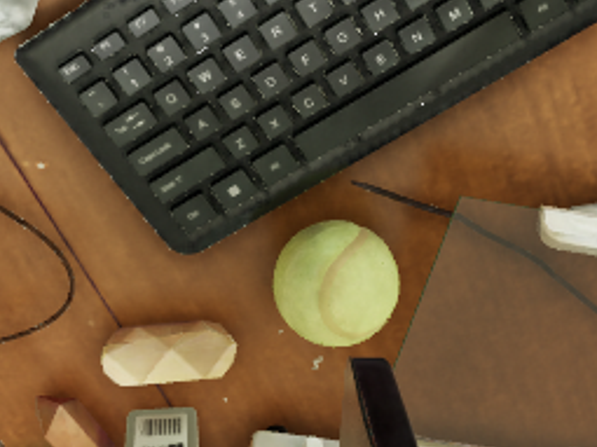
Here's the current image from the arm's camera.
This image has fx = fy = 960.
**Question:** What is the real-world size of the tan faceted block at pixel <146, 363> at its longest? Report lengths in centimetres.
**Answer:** 7.3 centimetres

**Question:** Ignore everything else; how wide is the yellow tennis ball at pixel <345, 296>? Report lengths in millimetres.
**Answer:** 60 millimetres

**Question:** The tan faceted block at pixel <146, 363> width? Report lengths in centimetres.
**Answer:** 3.2 centimetres

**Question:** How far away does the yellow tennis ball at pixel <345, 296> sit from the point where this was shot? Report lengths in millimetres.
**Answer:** 459 millimetres

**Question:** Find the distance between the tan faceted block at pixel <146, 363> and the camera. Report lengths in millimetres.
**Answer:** 519 millimetres

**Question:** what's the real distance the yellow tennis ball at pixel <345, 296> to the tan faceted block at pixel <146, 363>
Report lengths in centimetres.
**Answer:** 12.2 centimetres

